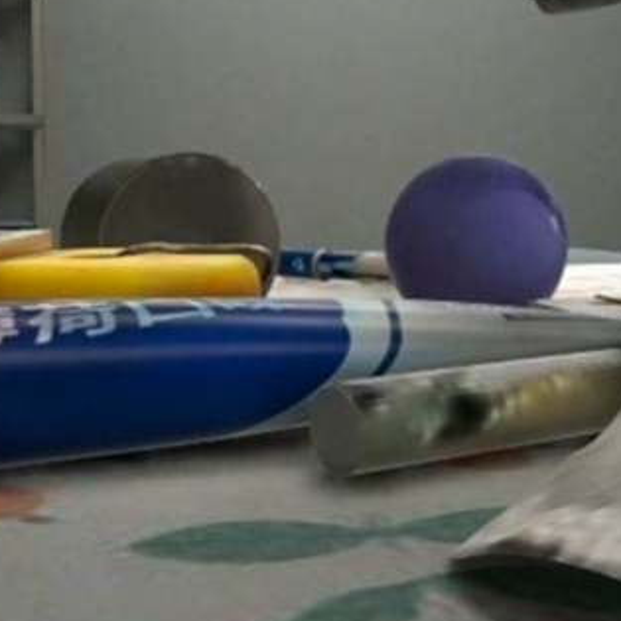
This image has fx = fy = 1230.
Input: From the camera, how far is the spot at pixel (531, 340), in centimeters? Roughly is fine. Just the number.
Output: 27
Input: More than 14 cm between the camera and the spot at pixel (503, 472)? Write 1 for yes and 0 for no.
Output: 1
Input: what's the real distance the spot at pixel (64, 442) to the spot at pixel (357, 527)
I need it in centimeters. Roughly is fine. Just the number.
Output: 6
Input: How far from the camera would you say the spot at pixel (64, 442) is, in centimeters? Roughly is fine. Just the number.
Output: 24
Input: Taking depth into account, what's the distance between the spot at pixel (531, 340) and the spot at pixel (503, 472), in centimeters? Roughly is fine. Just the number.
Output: 4
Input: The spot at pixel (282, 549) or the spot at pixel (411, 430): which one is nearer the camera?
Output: spot at pixel (282, 549)
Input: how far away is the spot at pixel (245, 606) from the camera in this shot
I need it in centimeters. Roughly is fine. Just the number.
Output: 17
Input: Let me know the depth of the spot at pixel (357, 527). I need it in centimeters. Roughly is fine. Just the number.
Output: 20
